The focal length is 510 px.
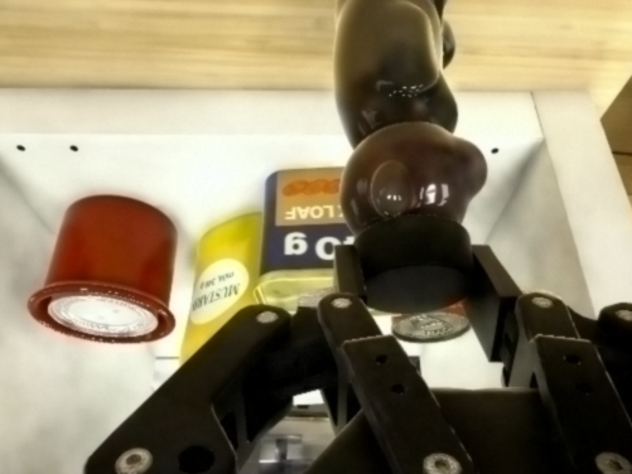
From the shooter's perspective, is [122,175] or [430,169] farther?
[122,175]

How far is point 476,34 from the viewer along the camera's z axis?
29.3 cm

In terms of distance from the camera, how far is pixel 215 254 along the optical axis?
0.358m

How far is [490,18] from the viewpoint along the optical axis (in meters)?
0.284

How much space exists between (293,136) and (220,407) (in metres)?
0.228

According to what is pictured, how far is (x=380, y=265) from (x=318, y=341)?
0.038 metres

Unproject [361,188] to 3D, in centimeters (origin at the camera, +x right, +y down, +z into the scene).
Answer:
(1.5, -1.5, 16.3)

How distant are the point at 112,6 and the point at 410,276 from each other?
0.752 ft

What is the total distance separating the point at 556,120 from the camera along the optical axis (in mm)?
310

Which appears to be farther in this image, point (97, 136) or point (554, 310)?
point (97, 136)

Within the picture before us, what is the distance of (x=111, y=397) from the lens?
1.603 ft

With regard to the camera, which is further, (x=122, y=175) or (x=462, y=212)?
(x=122, y=175)

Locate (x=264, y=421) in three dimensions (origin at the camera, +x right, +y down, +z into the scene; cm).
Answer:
(-1.2, 4.4, 11.7)

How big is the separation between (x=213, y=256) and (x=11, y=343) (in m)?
0.142

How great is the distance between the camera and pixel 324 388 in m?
0.127

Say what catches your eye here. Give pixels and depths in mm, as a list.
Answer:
- red mug [128,256]: 325 mm
- dark brown bottle [405,109]: 175 mm

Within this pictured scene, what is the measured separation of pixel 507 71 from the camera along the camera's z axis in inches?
12.33

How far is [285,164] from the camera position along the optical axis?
32.4cm
